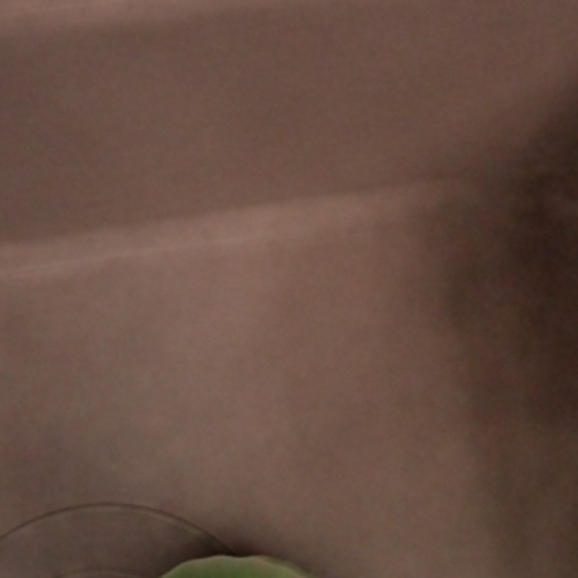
[request] How far back from the lens is pixel [307, 30]?
[reply] It's 12.7 cm away.
[request] From where the camera stands, is pixel [570, 76] or pixel [93, 503] closer?
[reply] It looks like pixel [570, 76] is nearer.
[request] Estimate the camera's range to pixel [440, 529].
[reply] 17.3 cm or so.
[request] Does pixel [188, 243] sit beyond the 30 cm mark from the camera? Answer yes or no.
[reply] No
[request] Pixel [572, 257] is less than 40 cm from camera, true? Answer yes or no.
[reply] Yes
[request] How far apart, point to point, are pixel [570, 76] and pixel [440, 529]?
[reply] Estimated: 6.9 cm.
[request] Depth of pixel [285, 413] from the viewer?
[reply] Maybe 17.8 cm.
